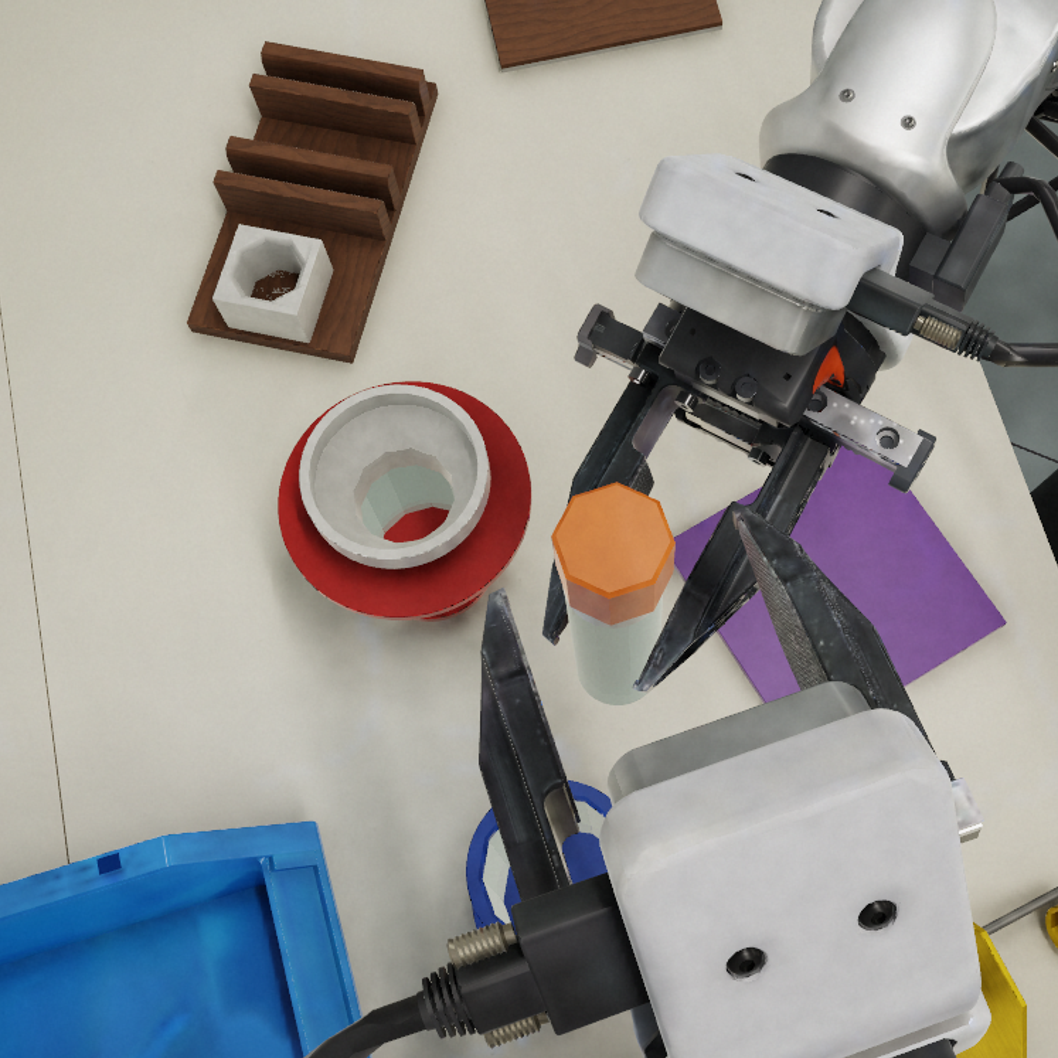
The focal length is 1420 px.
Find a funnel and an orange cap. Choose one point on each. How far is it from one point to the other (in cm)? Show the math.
Funnel: pixel (374, 438), depth ≈ 50.4 cm
Orange cap: pixel (602, 584), depth ≈ 30.3 cm
Difference in the image plane ≈ 9.5 cm
Depth difference = 50.4 − 30.3 = 20.1 cm
Straight-line distance = √(difference in the image plane² + depth difference²) = √(9.5² + 20.1²) = 22.2 cm
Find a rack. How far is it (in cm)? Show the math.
Position in the image: (346, 153)
Edges: (260, 345), (351, 56)
Apparent span = √((351 − 260)² + (345 − 56)²) = 303 px
True span ≈ 13.4 cm
Depth = focal length × true span ÷ apparent span = 1420 × 13.4 ÷ 303 = 62.8 cm
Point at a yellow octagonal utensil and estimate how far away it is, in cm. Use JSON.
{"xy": [1009, 1047], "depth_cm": 46.7}
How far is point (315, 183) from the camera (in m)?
0.61
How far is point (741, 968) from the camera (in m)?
0.20
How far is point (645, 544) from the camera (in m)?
0.31
